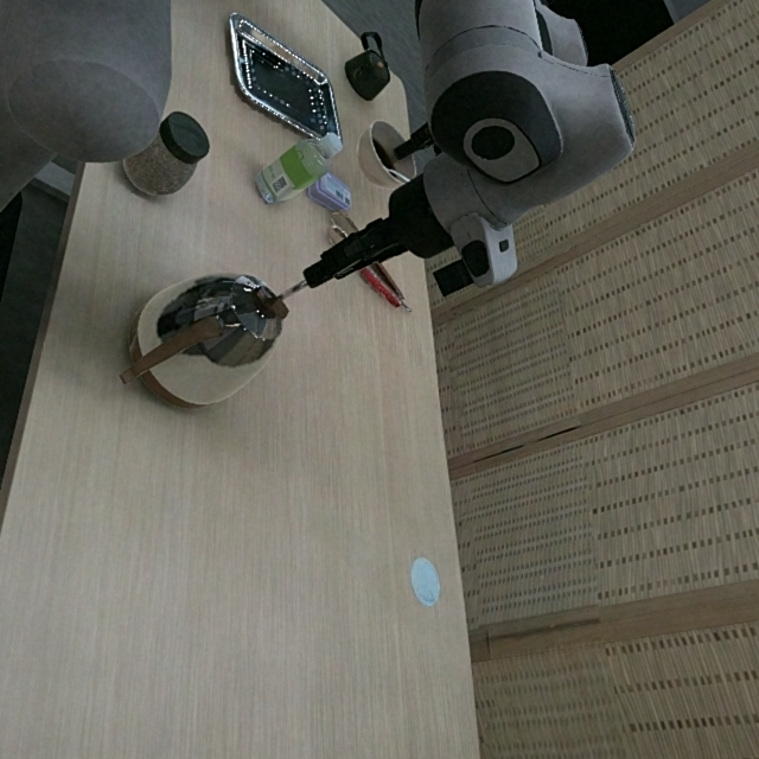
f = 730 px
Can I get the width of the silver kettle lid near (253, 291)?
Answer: About 7.7 cm.
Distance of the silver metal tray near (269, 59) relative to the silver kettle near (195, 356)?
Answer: About 75.6 cm.
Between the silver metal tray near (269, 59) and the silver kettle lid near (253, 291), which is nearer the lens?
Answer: The silver kettle lid.
